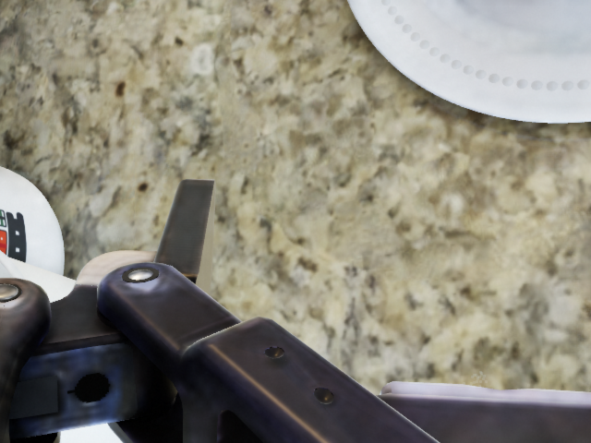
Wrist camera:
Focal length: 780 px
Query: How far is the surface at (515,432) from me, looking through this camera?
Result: 9.4 cm
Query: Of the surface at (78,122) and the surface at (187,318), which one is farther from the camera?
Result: the surface at (78,122)
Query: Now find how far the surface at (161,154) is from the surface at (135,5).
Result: 7.8 cm
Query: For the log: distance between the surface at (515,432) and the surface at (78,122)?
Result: 31.5 cm
